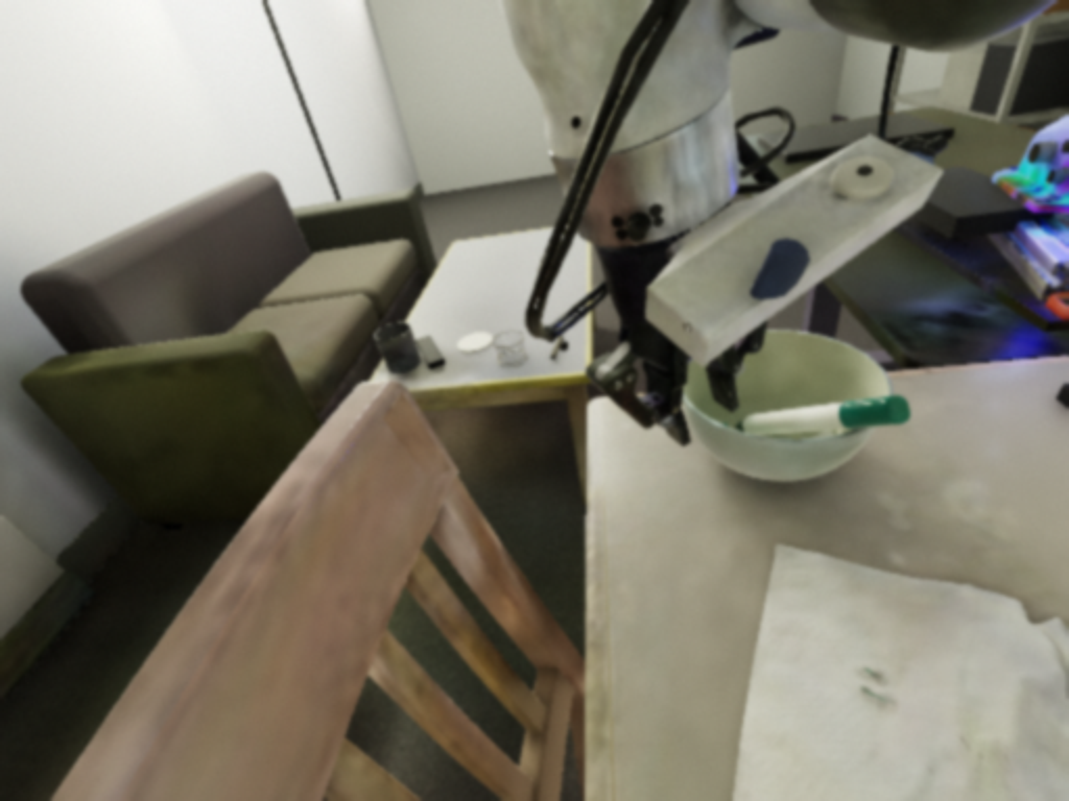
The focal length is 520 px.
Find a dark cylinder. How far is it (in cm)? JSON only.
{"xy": [389, 336], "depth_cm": 131.5}
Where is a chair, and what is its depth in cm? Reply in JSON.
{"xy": [370, 468], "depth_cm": 33.7}
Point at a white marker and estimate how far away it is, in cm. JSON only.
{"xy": [775, 420], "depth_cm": 39.9}
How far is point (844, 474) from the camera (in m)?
0.410
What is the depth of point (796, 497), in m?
0.400
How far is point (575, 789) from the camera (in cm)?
90.7
